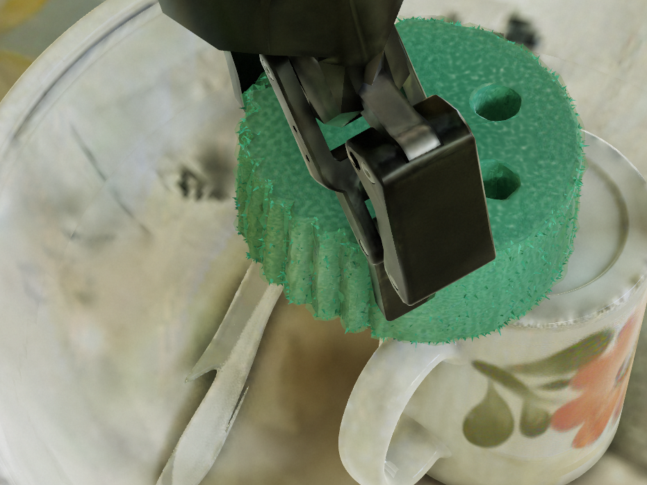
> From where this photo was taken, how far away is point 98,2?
106.7 cm
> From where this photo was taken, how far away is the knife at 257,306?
95.9 cm
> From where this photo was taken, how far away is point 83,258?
95.2 cm
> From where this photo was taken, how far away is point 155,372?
94.5 cm
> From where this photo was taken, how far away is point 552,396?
88.2 cm
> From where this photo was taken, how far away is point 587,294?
85.7 cm
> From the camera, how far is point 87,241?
95.6 cm
